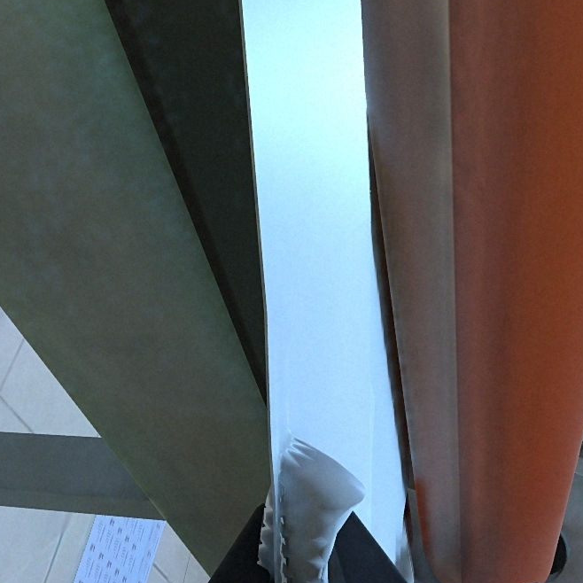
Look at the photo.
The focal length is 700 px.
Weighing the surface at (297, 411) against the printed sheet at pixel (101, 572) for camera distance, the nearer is the surface at (297, 411).
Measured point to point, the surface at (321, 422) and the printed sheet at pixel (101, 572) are 1872 millimetres apart.
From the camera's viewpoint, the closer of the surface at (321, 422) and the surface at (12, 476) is the surface at (321, 422).
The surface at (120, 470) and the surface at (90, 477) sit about 39 millimetres from each other.
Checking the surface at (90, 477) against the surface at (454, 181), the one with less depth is the surface at (454, 181).
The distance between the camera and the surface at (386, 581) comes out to 79 millimetres.
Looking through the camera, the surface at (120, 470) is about 855 millimetres away.
